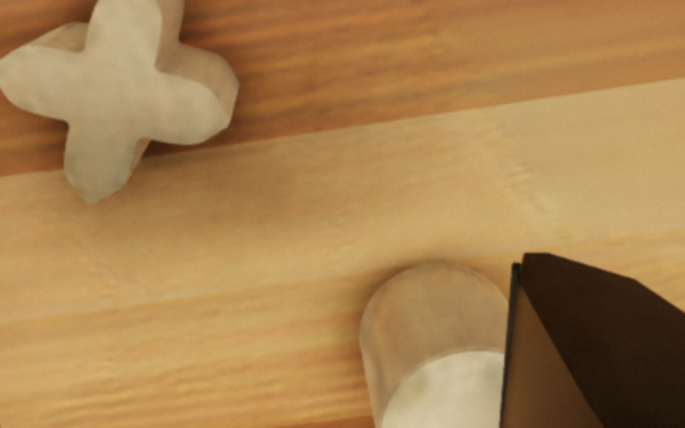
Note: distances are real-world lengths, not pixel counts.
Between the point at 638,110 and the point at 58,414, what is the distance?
0.12 meters

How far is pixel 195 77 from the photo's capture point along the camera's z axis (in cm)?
10.4

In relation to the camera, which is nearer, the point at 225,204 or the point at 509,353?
the point at 509,353

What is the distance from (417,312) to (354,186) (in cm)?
2.5

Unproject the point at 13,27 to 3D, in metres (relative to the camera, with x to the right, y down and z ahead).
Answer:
(-0.055, -0.031, 0.120)

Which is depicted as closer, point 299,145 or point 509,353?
point 509,353

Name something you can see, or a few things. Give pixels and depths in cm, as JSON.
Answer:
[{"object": "wooden plus", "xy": [149, 83], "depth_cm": 10.1}]

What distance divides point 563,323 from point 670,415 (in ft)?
0.04

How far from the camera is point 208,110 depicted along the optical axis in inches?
4.06

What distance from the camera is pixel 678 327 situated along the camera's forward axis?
6.4 cm

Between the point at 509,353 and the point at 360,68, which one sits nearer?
the point at 509,353

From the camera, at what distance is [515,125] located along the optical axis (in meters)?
0.13

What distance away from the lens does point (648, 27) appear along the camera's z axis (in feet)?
0.42

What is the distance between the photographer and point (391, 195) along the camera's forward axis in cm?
13.7

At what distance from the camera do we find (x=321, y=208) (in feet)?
0.45

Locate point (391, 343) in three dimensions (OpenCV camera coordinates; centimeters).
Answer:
(0.8, 2.1, 12.5)

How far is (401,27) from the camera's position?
12.5cm
